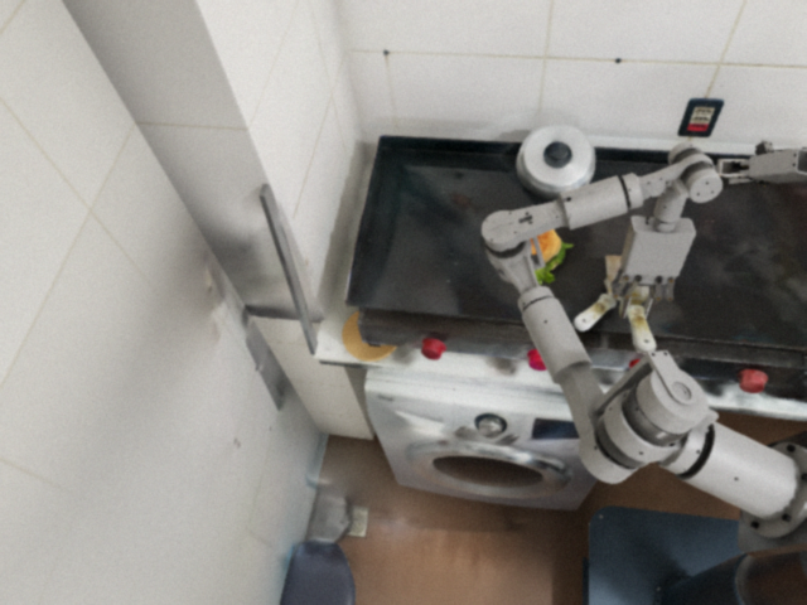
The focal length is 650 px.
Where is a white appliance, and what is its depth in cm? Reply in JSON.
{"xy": [479, 459], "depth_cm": 167.8}
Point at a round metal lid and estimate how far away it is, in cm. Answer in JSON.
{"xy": [551, 169], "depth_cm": 142.5}
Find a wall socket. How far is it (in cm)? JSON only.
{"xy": [709, 111], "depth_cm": 146.9}
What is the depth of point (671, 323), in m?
1.283
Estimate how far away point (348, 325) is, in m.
1.537
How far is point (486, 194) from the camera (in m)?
1.481
